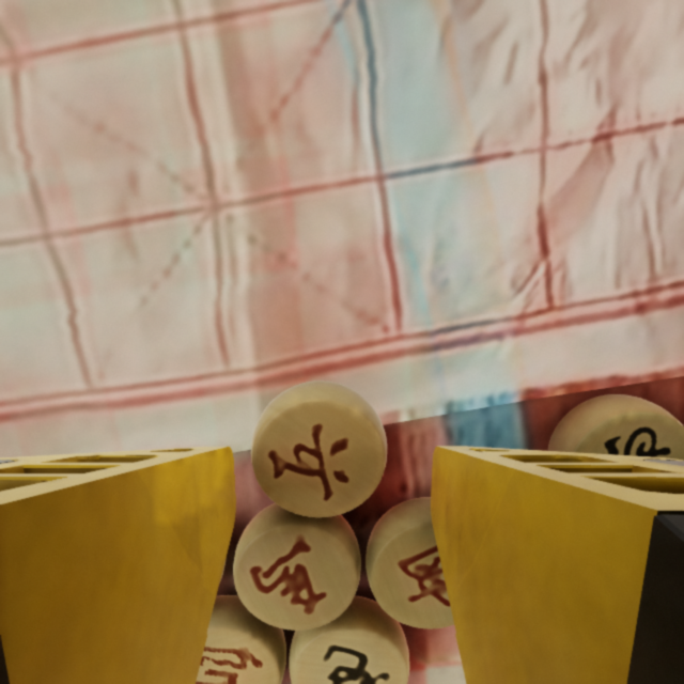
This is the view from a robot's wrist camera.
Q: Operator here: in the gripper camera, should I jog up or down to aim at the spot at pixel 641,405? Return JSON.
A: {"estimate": "up"}
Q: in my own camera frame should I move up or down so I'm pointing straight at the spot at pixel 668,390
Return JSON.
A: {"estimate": "up"}
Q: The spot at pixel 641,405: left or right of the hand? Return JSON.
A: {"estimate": "right"}
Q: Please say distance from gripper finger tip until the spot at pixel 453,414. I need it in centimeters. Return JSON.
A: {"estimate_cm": 3}
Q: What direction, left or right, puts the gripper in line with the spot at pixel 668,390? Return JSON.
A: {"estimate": "right"}
